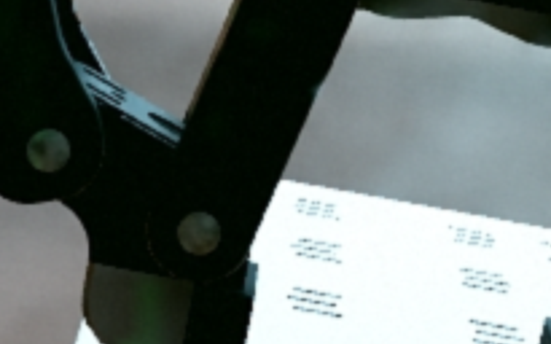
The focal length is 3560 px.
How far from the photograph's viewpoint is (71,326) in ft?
1.891

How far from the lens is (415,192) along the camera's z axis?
75.2 cm

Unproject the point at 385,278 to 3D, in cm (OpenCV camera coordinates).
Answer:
(1.6, 1.6, 53.0)

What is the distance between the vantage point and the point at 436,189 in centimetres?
76.0

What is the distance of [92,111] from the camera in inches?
15.47

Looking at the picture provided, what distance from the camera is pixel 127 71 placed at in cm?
83.9

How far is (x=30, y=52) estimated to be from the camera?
39.1cm

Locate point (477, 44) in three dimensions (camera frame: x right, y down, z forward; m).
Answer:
(0.056, -0.036, 0.995)

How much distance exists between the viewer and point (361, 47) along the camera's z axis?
37.33 inches

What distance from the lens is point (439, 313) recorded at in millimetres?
511

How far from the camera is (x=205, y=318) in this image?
39.9 cm
